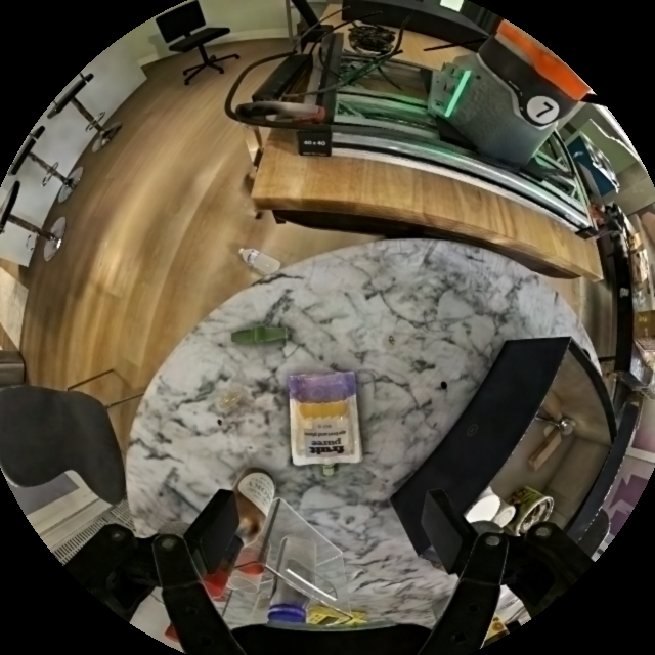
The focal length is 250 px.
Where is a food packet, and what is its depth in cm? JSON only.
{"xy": [322, 430], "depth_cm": 24.7}
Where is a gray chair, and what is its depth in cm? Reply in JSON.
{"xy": [86, 437], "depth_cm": 54.2}
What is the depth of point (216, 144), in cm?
111.3
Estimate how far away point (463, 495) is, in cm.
16.8
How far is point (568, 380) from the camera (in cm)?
21.8
